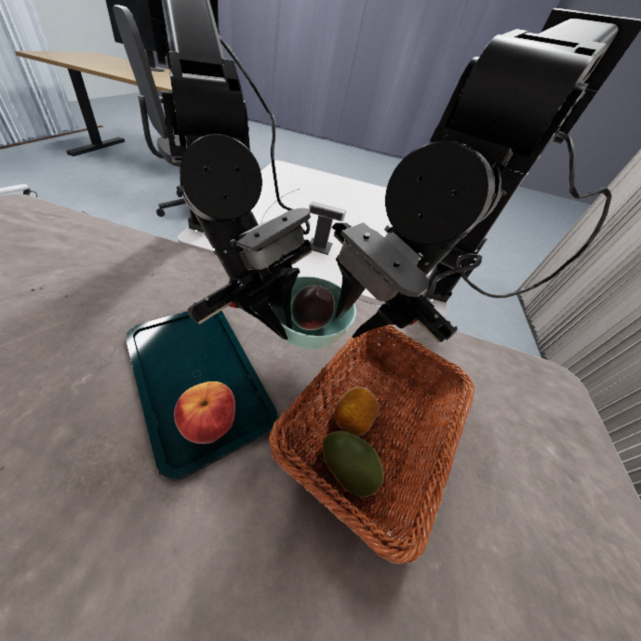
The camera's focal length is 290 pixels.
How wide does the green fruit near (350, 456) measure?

2.3 inches

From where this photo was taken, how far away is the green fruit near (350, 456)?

13.6 inches

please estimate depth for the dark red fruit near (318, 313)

15.6 inches

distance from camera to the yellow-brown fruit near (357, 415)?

15.4 inches

